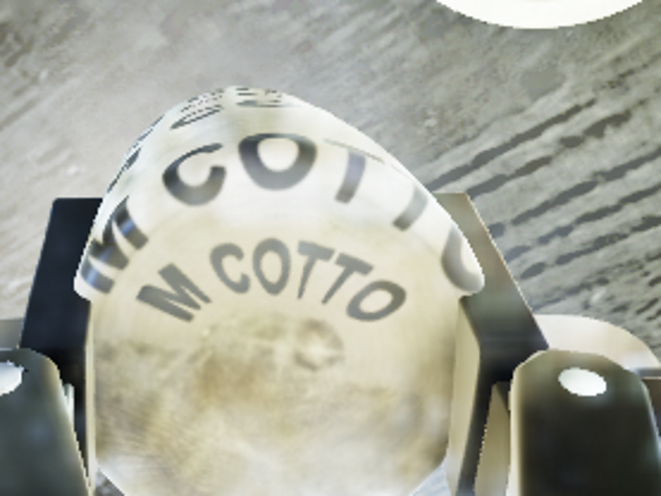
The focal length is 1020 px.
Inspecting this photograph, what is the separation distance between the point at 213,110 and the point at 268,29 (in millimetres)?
141

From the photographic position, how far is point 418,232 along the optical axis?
0.112m

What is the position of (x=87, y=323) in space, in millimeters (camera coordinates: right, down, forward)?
(-25, 8, 105)

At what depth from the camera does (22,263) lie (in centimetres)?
28.9

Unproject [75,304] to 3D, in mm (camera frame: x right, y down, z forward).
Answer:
(-27, 6, 107)

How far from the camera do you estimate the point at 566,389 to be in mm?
98

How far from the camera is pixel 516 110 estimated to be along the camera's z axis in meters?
0.285

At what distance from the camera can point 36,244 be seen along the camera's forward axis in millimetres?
287

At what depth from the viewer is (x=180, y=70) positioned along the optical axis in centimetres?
26.6

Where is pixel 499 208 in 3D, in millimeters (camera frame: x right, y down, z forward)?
(48, -12, 300)

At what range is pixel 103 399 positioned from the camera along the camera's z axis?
0.112m

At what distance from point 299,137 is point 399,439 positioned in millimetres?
36

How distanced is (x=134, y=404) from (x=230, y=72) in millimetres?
168

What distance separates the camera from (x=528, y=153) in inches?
11.50

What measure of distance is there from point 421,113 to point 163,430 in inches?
7.16

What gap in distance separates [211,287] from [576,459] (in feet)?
0.137

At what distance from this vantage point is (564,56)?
27.9 cm
